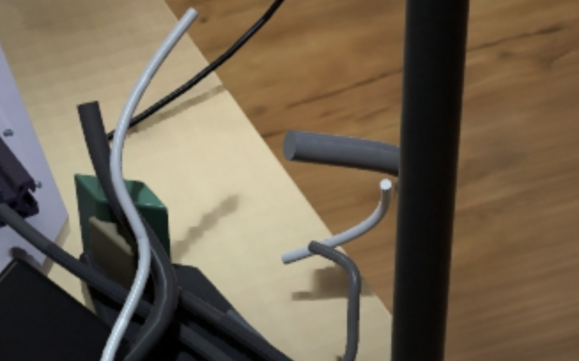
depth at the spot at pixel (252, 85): 2.30 m
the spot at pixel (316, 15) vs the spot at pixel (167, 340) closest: the spot at pixel (167, 340)
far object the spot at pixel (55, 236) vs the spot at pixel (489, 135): the spot at pixel (489, 135)
